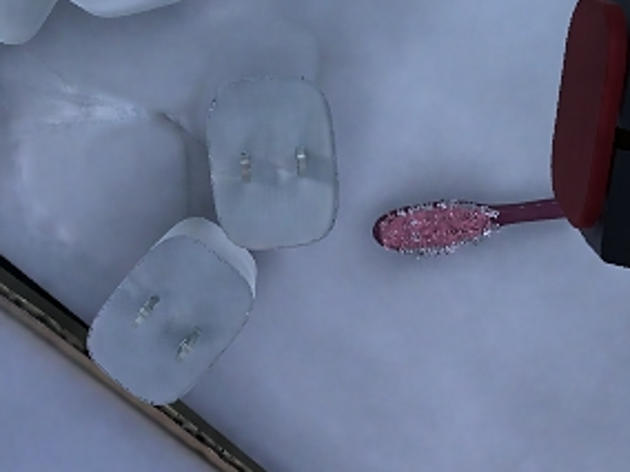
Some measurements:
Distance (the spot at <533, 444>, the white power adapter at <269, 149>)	13 centimetres.
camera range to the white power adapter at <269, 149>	22 centimetres.
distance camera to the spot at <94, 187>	26 centimetres.
